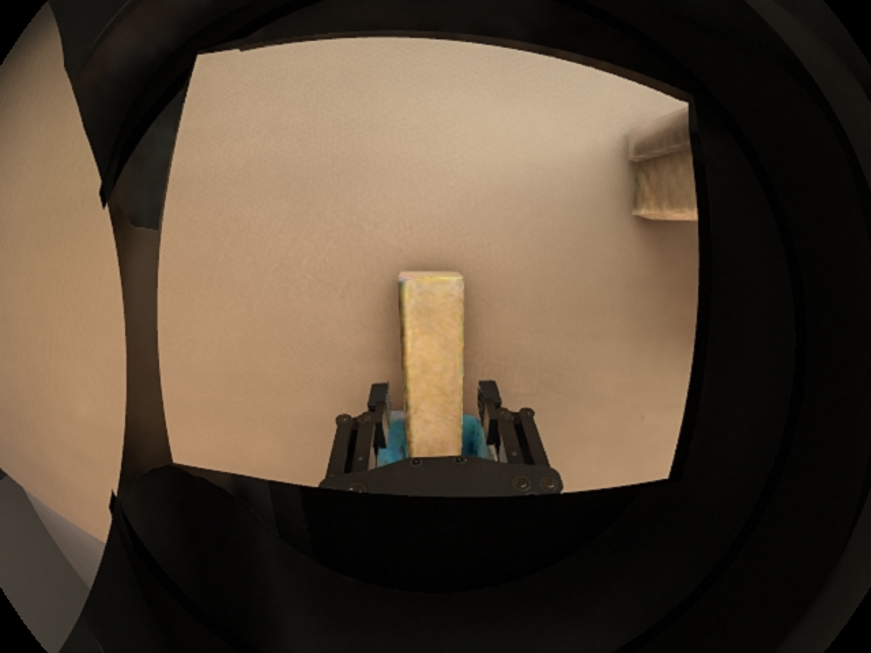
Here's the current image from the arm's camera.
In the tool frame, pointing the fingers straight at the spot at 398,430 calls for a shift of 2.4 centimeters to the left and 5.4 centimeters down.
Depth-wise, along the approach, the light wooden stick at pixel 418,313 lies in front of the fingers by 1.7 centimeters.
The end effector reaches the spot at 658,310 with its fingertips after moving 16.1 centimeters to the right, 2.3 centimeters up and 4.5 centimeters forward.
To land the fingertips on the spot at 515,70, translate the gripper 5.3 centimeters to the right, 17.2 centimeters up and 8.4 centimeters forward.
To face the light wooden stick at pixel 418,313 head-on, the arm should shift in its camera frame up.
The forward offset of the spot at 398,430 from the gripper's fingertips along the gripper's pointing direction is 2.3 centimeters.
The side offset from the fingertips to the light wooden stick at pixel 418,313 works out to 0.7 centimeters to the left.
